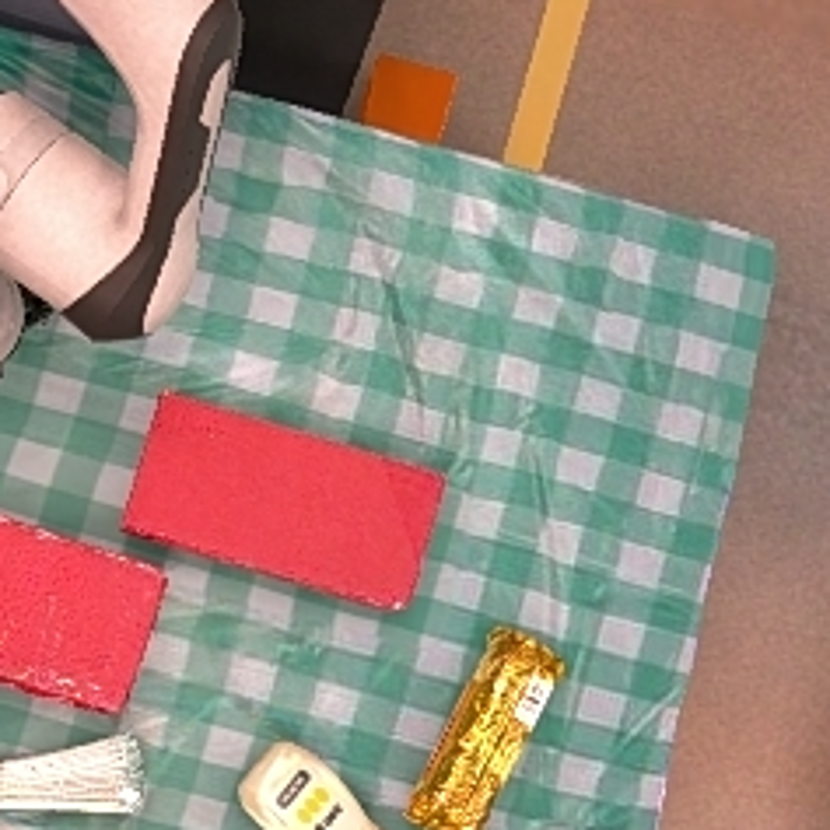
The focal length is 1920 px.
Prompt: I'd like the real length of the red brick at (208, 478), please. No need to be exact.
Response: 23 cm

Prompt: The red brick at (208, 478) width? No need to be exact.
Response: 11 cm

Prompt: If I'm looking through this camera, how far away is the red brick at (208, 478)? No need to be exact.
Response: 150 cm

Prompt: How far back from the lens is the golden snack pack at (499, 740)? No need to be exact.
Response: 150 cm

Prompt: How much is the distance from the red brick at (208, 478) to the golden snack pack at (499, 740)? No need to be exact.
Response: 31 cm

